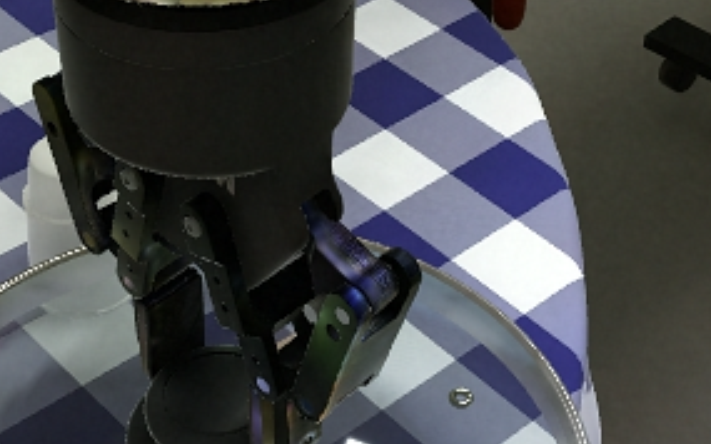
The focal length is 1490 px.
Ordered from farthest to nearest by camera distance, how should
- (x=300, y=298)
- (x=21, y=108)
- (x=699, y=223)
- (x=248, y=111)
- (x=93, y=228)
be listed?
(x=699, y=223)
(x=21, y=108)
(x=93, y=228)
(x=300, y=298)
(x=248, y=111)

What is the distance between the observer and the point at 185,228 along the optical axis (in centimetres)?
39.6

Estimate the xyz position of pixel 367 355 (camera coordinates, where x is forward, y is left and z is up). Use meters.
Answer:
(0.398, -0.003, -0.036)

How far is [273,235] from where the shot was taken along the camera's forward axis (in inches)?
15.13

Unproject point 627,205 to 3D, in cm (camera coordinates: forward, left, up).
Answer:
(192.3, -35.2, 2.1)

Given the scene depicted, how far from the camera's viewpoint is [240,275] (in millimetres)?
402

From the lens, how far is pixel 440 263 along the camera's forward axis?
0.648m

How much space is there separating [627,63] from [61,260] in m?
1.695

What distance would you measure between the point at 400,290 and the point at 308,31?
0.076m

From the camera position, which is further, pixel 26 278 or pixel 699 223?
pixel 699 223

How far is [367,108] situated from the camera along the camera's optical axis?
73.2 centimetres

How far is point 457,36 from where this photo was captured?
0.781 metres

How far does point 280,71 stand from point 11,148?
38.1 cm

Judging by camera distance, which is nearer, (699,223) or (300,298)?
(300,298)

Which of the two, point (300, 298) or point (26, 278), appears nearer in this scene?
point (300, 298)

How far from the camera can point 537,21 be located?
7.370ft

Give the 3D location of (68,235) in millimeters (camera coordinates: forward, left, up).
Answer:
(593, 113, -5)

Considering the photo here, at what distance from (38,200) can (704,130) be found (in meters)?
1.582

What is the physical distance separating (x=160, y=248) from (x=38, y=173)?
159 mm

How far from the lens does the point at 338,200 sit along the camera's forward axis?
15.25 inches

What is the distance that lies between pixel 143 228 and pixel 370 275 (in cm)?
7.8

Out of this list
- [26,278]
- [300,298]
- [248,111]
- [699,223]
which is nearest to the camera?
[248,111]

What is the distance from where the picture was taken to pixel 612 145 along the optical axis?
201.8 centimetres
